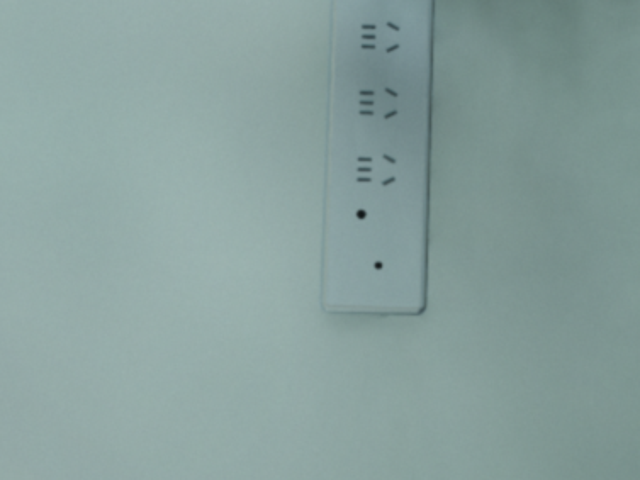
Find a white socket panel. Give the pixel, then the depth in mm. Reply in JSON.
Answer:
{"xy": [362, 199], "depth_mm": 2268}

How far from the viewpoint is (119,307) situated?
224.8 cm

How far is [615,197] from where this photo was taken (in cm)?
227.1

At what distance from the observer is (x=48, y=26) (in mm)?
2315

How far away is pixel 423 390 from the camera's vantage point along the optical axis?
2228 millimetres

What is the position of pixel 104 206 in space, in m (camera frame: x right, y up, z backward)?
(-0.124, 0.019, -2.272)

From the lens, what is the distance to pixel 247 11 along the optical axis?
91.23 inches

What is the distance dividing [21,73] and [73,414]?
21.4cm

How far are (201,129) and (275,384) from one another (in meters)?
0.16

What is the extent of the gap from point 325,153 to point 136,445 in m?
0.21

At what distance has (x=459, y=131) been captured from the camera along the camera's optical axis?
228.7 centimetres

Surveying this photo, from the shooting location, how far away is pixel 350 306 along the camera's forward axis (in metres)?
2.24

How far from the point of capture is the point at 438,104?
90.30 inches

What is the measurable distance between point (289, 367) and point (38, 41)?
0.25 m

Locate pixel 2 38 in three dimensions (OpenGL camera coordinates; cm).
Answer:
(-18.5, 11.8, -231.2)
